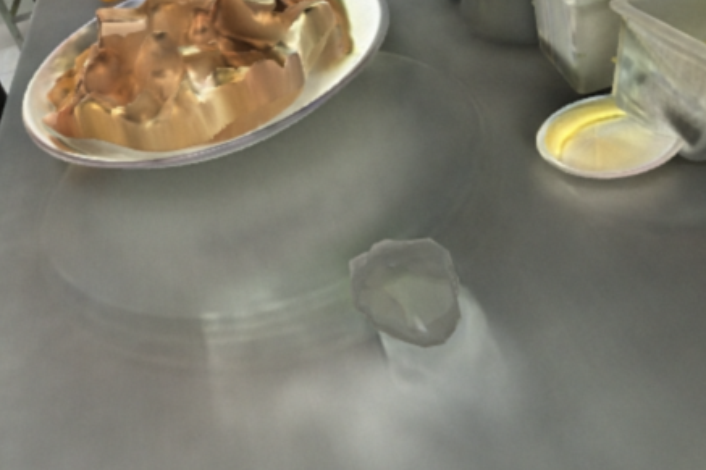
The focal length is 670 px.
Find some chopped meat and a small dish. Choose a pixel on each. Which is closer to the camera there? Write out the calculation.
Chopped meat: pixel (251, 89), depth ≈ 41.1 cm
Small dish: pixel (595, 139), depth ≈ 36.3 cm
Depths: 36.3 < 41.1
Closer: small dish
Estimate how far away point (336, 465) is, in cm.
26.9
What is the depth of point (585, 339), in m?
0.284
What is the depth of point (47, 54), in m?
0.642
